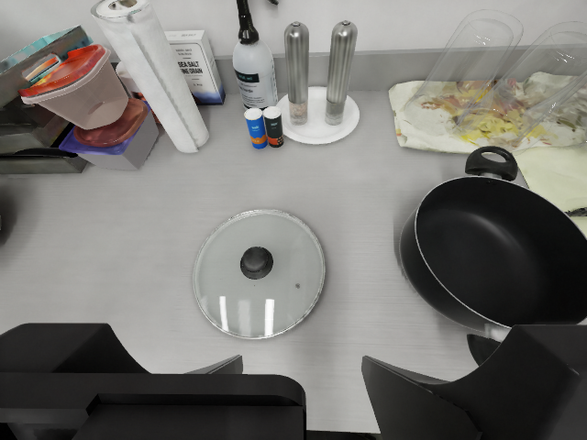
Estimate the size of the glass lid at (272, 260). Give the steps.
Actual size ~ 24.3 cm
Opposite edges: (210, 322), (307, 226)
Apparent size = sqrt((307 - 210)**2 + (322 - 226)**2) = 136 px
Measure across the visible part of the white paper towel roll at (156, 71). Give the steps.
Actual size ~ 9.0 cm
Opposite edges: (136, 84), (175, 59)
Apparent size = sqrt((175 - 136)**2 + (84 - 59)**2) = 46 px
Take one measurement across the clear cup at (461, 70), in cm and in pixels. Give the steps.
Actual size ~ 12.7 cm
Opposite edges: (440, 56), (493, 91)
Apparent size = sqrt((493 - 440)**2 + (91 - 56)**2) = 64 px
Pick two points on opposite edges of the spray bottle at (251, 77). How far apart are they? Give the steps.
Actual size ~ 9.6 cm
Opposite edges: (237, 79), (274, 74)
Apparent size = sqrt((274 - 237)**2 + (79 - 74)**2) = 37 px
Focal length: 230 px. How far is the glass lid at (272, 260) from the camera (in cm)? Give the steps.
Distance = focal length * actual size / apparent size = 230 * 24.3 / 136 = 41.1 cm
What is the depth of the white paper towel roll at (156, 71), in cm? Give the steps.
Distance = focal length * actual size / apparent size = 230 * 9.0 / 46 = 45.0 cm
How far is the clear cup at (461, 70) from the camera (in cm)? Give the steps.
Distance = focal length * actual size / apparent size = 230 * 12.7 / 64 = 45.6 cm
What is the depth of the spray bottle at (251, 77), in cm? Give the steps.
Distance = focal length * actual size / apparent size = 230 * 9.6 / 37 = 59.7 cm
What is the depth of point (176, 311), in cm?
41.4
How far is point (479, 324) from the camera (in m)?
0.321
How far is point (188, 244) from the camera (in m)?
0.475
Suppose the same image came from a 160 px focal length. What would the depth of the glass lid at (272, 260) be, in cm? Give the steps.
Distance = focal length * actual size / apparent size = 160 * 24.3 / 136 = 28.6 cm
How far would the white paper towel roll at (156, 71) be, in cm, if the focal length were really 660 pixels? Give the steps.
Distance = focal length * actual size / apparent size = 660 * 9.0 / 46 = 129.1 cm
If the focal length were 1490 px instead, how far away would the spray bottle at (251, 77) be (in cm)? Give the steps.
Distance = focal length * actual size / apparent size = 1490 * 9.6 / 37 = 386.6 cm
